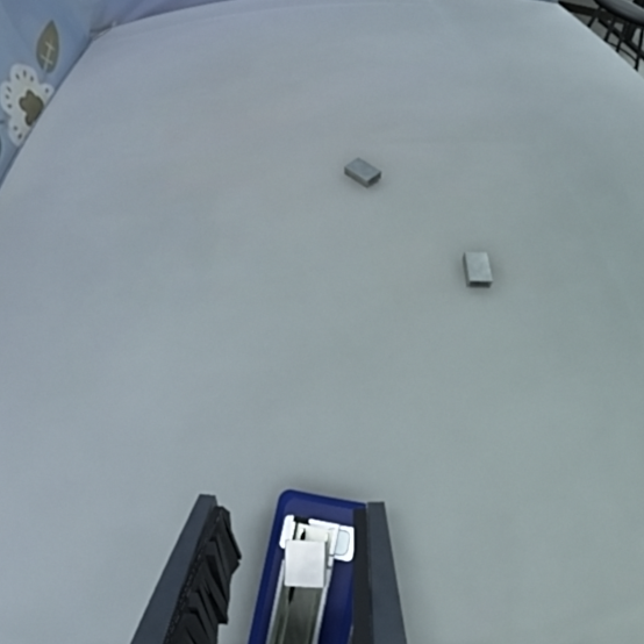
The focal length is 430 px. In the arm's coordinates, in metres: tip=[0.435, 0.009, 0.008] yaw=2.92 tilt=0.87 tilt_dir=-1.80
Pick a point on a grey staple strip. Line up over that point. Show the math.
Grey staple strip: at (298, 552)
Where the gripper would land: (310, 533)
Gap right in the image: about -0.002 m
Gap up in the image: about -0.007 m
Image right, in the arm's axes = (cos(yaw), sin(yaw)) = (cos(2.92), sin(2.92)) = (-0.976, 0.220)
Image up, in the arm's axes = (-sin(yaw), cos(yaw)) = (-0.220, -0.976)
Move = gap right * image right + gap up * image up = -0.002 * (-0.976, 0.220) + (-0.007) * (-0.220, -0.976) = (0.003, 0.006) m
Target = tip + move = (0.435, 0.009) + (0.003, 0.006) = (0.438, 0.015) m
Distance to move = sqrt(0.003^2 + 0.006^2) = 0.007 m
Lined up to begin with (within 0.02 m)? 0.007 < 0.02, so yes
